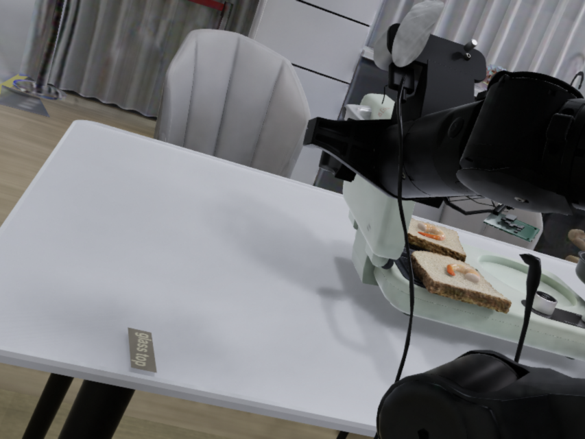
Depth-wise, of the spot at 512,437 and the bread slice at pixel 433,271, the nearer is the spot at 512,437.
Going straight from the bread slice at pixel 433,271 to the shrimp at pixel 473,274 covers 5 cm.
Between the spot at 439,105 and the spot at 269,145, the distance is 172 cm.
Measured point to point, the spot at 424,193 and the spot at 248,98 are 176 cm apart.
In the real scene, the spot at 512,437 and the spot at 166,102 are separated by 172 cm, point to point.
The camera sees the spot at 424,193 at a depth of 47 cm.
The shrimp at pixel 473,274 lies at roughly 87 cm from the camera.
